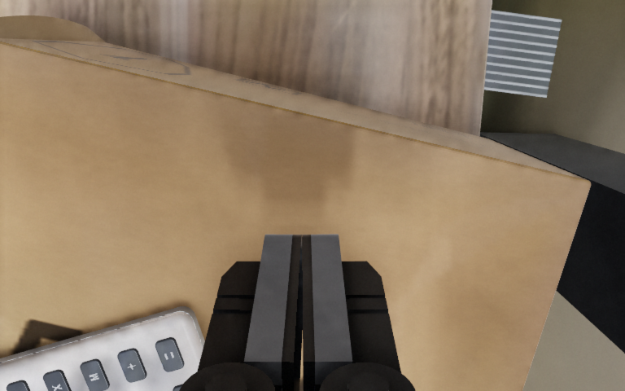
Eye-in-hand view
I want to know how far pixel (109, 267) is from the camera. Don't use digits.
fifteen centimetres
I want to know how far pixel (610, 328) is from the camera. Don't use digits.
sixty centimetres
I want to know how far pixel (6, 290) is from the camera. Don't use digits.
fifteen centimetres
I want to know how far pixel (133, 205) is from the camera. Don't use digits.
fifteen centimetres
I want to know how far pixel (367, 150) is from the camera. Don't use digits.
fifteen centimetres
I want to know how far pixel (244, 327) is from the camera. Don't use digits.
ten centimetres
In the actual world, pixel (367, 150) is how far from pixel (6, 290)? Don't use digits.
nine centimetres
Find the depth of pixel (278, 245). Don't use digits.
eleven centimetres
